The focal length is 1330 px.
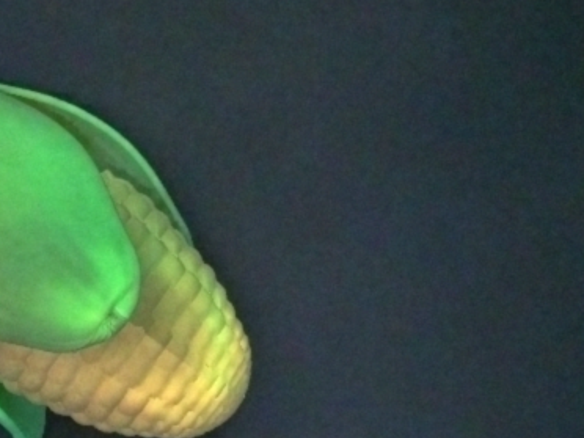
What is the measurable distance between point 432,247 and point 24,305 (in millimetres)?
91

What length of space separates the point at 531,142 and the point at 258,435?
8.3 cm

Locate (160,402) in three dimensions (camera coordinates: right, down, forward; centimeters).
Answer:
(-1.9, 2.7, 19.6)

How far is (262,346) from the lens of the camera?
9.12 inches

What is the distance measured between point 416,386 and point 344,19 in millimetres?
76

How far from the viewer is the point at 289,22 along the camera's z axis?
10.28 inches

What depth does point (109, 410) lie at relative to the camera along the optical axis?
19.7 cm

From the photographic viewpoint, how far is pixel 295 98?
10.01 inches

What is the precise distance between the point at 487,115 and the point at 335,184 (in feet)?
0.12

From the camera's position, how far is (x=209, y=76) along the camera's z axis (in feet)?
0.83

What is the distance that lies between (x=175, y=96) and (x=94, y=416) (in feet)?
0.24

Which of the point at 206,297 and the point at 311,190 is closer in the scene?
the point at 206,297

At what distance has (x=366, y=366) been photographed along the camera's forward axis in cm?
23.5

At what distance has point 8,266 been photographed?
182 mm

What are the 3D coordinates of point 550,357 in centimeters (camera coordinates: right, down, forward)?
(4.7, 2.5, 24.4)

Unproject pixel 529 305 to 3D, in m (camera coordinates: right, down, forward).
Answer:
(0.044, 0.016, 0.248)

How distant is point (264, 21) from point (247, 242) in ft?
0.15

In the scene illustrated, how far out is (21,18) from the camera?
9.73 inches

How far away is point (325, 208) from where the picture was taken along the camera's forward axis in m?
0.25
